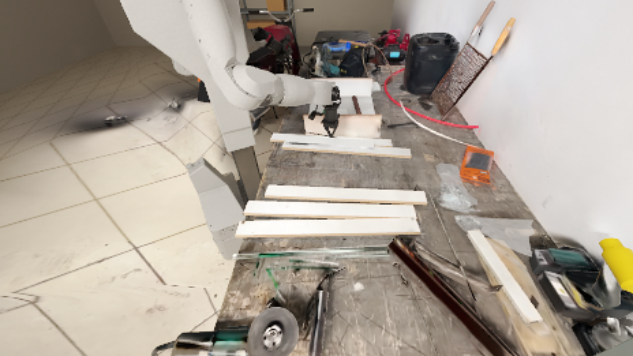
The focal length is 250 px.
Q1. Could you estimate how far the angle grinder at (243, 344) is from the camera?
Options: 618mm | 1306mm
A1. 618mm

Q2. If I'm looking through this camera, how far away is the long metal bar at (446, 268)?
Options: 164mm | 352mm | 759mm
A2. 759mm

Q3. How far off is the long white strip at (315, 195) from whoever took this picture?
Options: 1031mm | 1635mm
A3. 1031mm

Q4. How far does the black jerrycan at (422, 67) lie from the point of view of this shot?
Options: 1549mm | 382mm | 971mm | 609mm
A4. 1549mm

Q5. For this image, is the surface at (565, 283) less than 400mm away from the camera?
Options: No | Yes
A5. No

Q6. How big is the depth gap between the surface at (366, 145) and the surface at (240, 26)?
Options: 999mm | 463mm | 215mm | 2153mm
A6. 215mm

Q7. does the surface at (396, 193) sit closer to the lens than the surface at (510, 315) does
Options: No | Yes
A7. No

